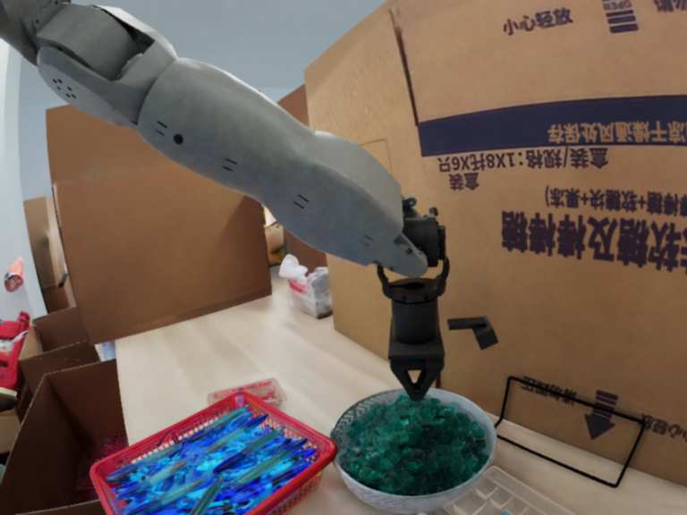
The dark green cubes at (411, 421) are at a depth of 44.8 cm.
The scene depth at the point at (579, 48) is 28.1 cm.
Comparing the point at (362, 153) and the point at (478, 431), the more distant object is the point at (478, 431).
The camera is separated from the point at (576, 291) by 37.2 cm.
From where the picture was taken, the point at (549, 217) is about 38.1 cm away.
Going straight from the point at (116, 153) to the dark green cubes at (411, 421) covers 106.7 cm.
